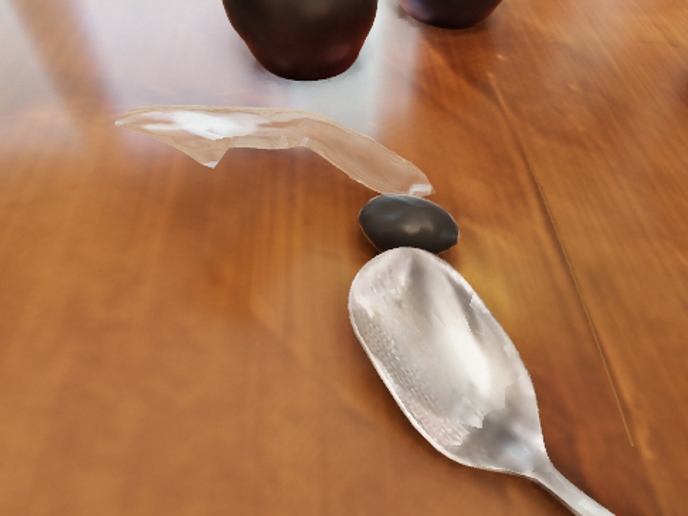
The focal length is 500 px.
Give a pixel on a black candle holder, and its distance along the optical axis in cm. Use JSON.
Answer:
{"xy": [321, 7], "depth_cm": 18.9}

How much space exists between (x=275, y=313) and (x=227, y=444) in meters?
0.04

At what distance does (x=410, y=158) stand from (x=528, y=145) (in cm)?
5.1

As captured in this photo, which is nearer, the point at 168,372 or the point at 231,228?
the point at 168,372

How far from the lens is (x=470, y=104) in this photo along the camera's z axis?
213 millimetres

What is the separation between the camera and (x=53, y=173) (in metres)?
0.18

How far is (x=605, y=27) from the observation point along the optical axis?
0.868 ft

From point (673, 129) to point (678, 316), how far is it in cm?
10.7

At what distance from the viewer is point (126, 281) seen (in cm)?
15.2

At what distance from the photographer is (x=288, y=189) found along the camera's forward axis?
177 millimetres

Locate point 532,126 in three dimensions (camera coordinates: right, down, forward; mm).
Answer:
(81, -56, 205)

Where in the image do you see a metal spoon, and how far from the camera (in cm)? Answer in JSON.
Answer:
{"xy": [465, 372], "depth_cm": 13.2}

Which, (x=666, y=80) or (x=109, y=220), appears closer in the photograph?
(x=109, y=220)

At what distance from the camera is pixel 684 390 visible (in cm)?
13.0

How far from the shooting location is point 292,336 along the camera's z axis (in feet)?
0.46

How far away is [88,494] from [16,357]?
0.04 metres

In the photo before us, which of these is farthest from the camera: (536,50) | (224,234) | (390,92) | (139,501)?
(536,50)

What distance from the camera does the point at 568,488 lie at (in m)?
0.11

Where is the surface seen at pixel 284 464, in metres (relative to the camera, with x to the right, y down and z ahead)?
(-0.013, 0.048, 0.120)
